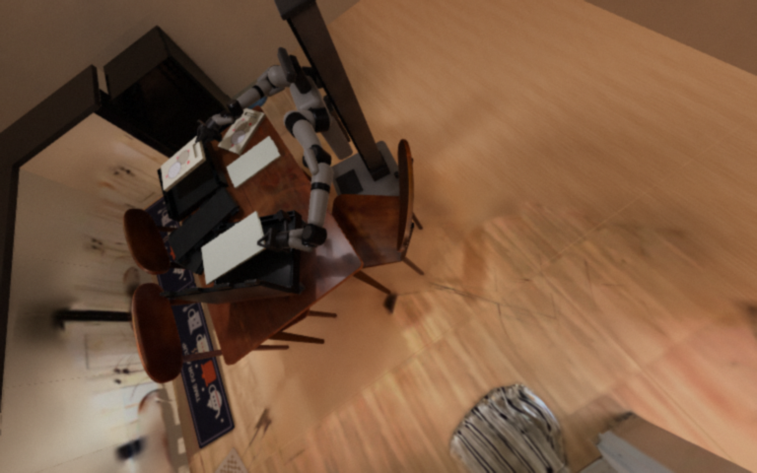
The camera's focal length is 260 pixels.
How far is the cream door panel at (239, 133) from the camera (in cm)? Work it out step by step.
True size ≈ 27.6 cm
Opposite edges: (228, 150), (255, 110)
Size in the image = √((255 − 228)² + (150 − 110)²) = 48 px
Distance = focal length × true size / size in the image = 260 × 27.6 / 48 = 149.5 cm
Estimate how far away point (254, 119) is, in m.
1.436
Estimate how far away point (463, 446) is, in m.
1.327
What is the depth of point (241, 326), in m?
1.061
